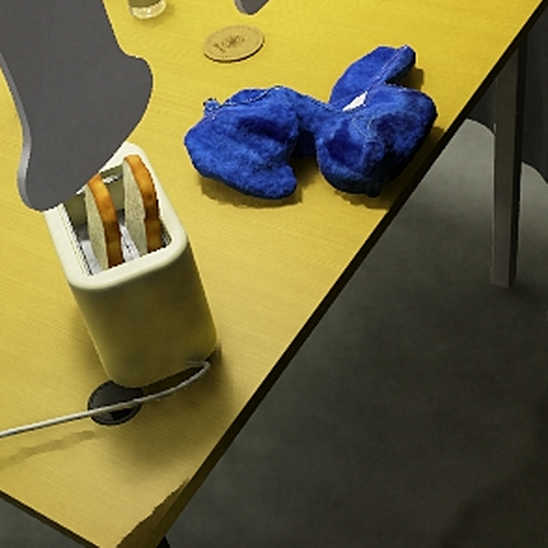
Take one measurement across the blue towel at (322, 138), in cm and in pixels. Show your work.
True span ≈ 30.6 cm
Opposite edges: (202, 175), (435, 104)
Span in the image = √((435 - 202)² + (175 - 104)²) = 244 px
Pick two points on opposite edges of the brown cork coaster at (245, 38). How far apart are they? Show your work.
True span ≈ 9.3 cm
Opposite edges: (203, 43), (262, 43)
Span in the image = 262 - 203 = 59 px
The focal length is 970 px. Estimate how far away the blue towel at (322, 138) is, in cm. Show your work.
Depth = focal length · true span / span in the image = 970 · 30.6 / 244 = 121.6 cm
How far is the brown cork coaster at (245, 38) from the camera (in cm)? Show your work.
Depth = focal length · true span / span in the image = 970 · 9.3 / 59 = 152.9 cm
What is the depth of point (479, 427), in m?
1.82
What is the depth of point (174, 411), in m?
1.02
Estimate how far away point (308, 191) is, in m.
1.23
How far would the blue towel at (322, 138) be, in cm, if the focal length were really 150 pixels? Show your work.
Depth = focal length · true span / span in the image = 150 · 30.6 / 244 = 18.8 cm
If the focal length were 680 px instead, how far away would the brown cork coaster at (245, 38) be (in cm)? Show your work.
Depth = focal length · true span / span in the image = 680 · 9.3 / 59 = 107.2 cm
